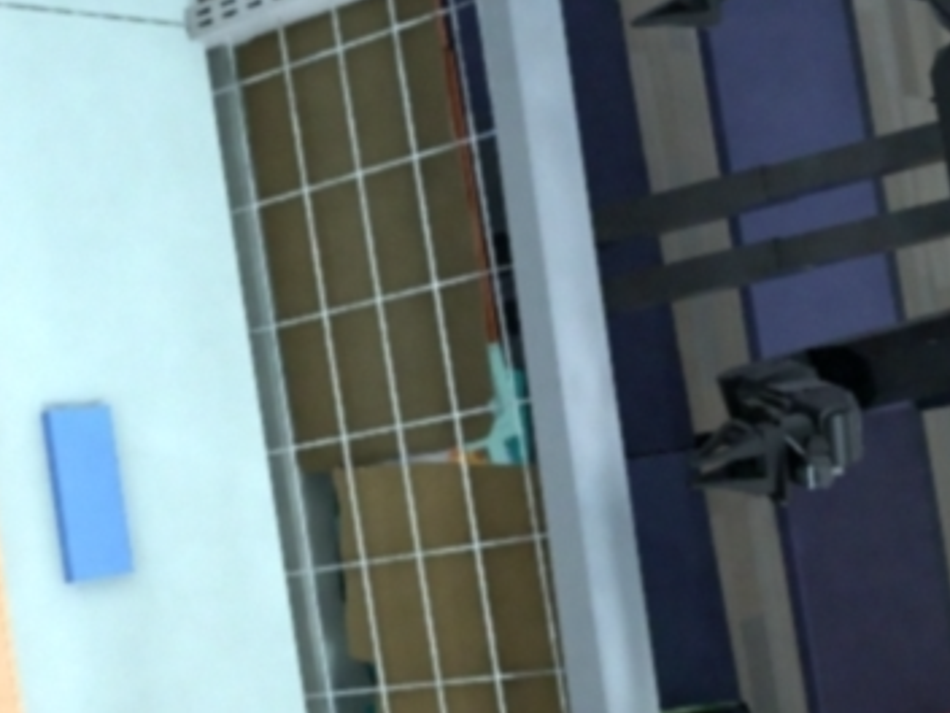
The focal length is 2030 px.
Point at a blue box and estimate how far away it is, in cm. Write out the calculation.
Pixel: (90, 455)
Edges: (75, 408), (99, 577)
Size in pixels = sqrt((99 - 75)^2 + (577 - 408)^2) = 171 px
Real size ≈ 14.0 cm
Depth = focal length * real size / size in pixels = 2030 * 14.0 / 171 = 166.2 cm
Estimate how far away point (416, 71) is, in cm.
175.8
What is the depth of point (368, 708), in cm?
184.9
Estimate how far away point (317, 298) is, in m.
1.833
